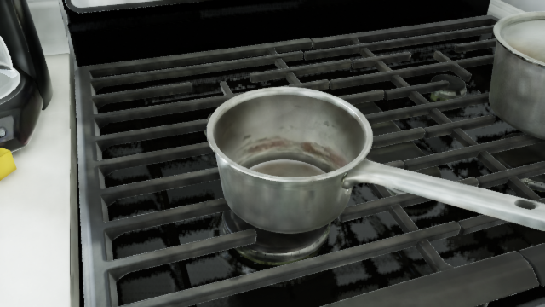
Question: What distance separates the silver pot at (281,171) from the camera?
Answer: 53.5cm

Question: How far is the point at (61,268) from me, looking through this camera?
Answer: 47.2cm

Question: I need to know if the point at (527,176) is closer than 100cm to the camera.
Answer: Yes

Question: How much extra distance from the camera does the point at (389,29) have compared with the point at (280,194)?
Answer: 44.9cm

